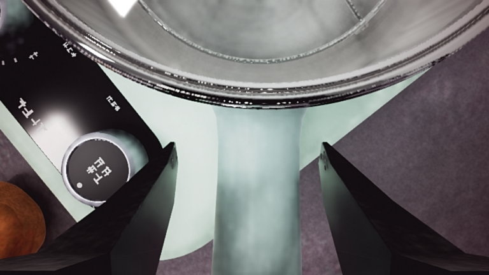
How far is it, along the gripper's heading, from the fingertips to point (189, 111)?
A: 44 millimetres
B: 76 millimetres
A
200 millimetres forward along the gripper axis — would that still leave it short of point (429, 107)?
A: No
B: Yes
A
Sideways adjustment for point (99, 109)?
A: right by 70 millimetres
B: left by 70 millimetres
B
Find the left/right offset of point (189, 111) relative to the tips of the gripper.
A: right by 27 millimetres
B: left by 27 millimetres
B
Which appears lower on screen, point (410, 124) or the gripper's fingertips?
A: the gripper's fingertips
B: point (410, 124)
A
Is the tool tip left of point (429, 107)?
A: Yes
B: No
A
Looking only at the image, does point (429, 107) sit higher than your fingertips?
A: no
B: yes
B
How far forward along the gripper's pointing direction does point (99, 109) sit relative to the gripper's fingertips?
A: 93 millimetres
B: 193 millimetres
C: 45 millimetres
C
